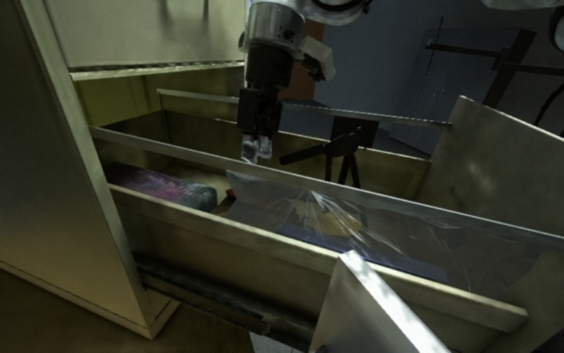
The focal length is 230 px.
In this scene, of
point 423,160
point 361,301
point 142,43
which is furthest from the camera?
point 423,160

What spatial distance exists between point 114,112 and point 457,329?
90.6cm

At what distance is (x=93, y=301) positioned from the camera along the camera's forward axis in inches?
16.16

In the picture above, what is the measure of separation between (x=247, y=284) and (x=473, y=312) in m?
0.24

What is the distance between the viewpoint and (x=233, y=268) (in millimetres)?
290

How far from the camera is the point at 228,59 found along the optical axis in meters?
0.43

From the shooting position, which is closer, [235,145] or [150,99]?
[235,145]

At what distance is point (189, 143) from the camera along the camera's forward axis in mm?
621

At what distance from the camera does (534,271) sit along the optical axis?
7.51 inches

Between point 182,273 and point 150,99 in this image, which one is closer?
point 182,273

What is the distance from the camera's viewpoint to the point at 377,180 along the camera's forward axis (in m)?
0.51

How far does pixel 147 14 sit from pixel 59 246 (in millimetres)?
356

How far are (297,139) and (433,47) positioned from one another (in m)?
0.80

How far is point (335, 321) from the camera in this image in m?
0.19

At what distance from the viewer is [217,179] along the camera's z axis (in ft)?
2.03

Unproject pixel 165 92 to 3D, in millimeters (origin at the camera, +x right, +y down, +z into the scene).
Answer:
(-288, -208, 558)

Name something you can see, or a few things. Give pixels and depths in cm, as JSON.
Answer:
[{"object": "small black tripod", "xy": [343, 148], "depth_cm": 32.5}]

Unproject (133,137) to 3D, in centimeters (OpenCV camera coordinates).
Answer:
(-15.5, -4.0, 23.5)
